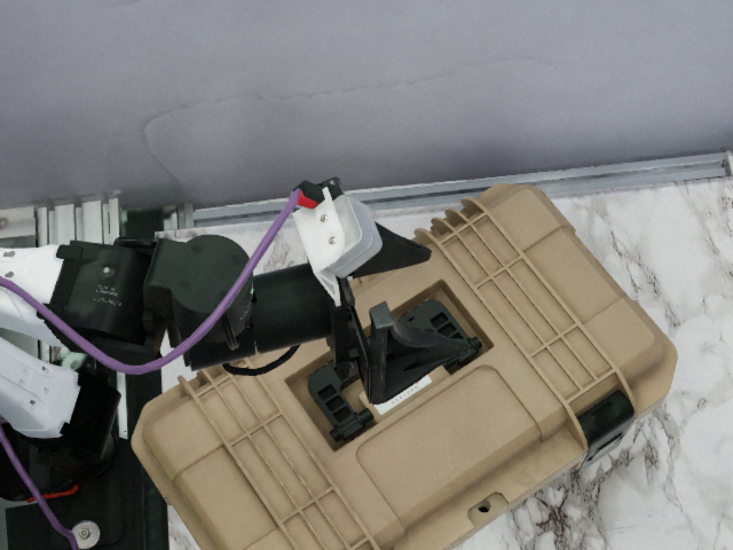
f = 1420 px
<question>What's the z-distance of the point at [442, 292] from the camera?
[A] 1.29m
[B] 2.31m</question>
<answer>[A] 1.29m</answer>
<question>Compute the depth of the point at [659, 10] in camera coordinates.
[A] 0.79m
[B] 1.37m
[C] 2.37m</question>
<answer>[B] 1.37m</answer>
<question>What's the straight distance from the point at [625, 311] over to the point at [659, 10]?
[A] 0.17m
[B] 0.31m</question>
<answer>[B] 0.31m</answer>
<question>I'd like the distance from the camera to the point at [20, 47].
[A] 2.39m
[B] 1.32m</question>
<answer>[B] 1.32m</answer>
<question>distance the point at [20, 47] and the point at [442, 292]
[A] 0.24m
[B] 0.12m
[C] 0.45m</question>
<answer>[C] 0.45m</answer>
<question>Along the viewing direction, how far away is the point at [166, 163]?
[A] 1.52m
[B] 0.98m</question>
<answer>[A] 1.52m</answer>
